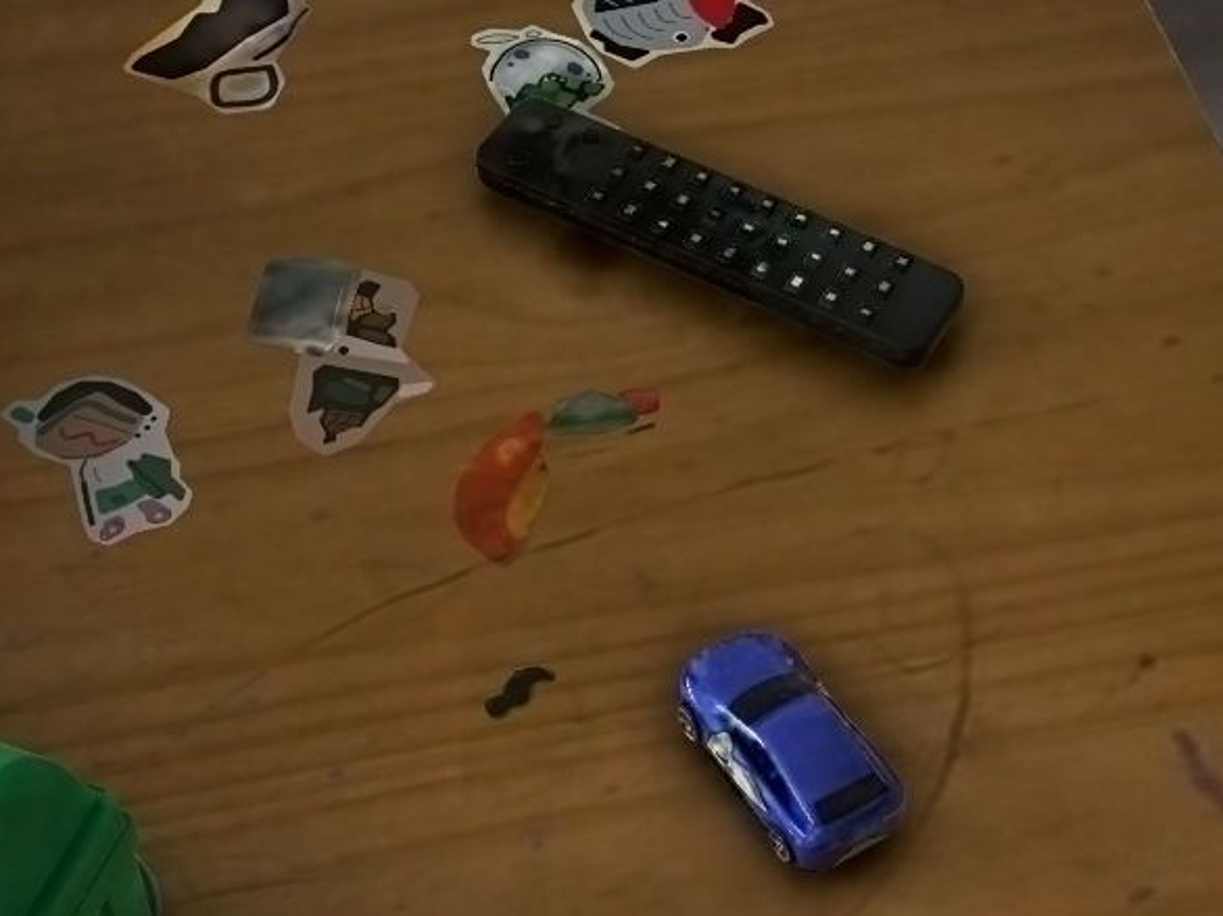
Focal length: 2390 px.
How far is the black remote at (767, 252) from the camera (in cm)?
75.0
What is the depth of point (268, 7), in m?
0.78
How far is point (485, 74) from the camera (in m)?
0.77
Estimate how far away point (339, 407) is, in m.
0.69
